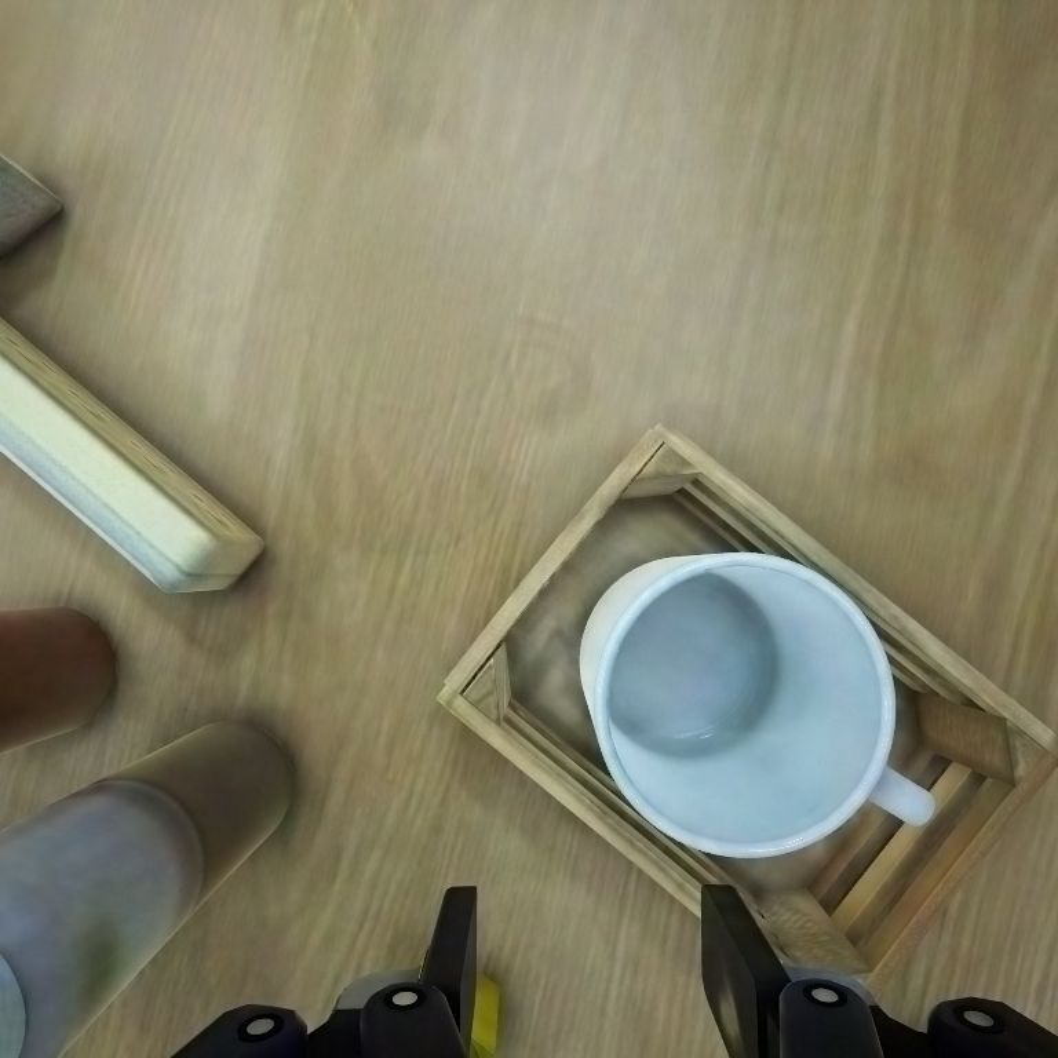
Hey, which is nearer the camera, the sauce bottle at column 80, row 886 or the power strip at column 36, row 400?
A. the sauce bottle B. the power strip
A.
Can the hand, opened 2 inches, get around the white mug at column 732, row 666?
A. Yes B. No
B.
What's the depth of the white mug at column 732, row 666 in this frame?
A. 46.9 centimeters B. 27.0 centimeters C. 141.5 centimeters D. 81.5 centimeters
B.
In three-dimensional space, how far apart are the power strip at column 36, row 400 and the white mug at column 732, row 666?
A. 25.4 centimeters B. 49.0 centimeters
A.
